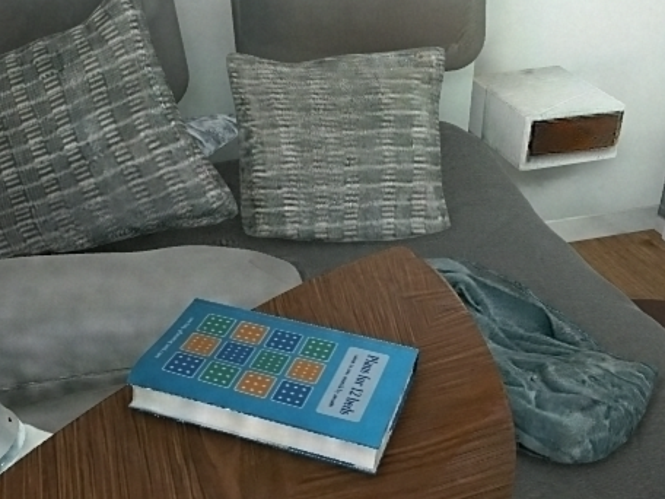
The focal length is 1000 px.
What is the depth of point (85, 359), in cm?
145.2
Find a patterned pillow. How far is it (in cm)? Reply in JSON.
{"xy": [110, 153], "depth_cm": 198.1}
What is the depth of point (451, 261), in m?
2.071
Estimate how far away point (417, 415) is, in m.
0.939
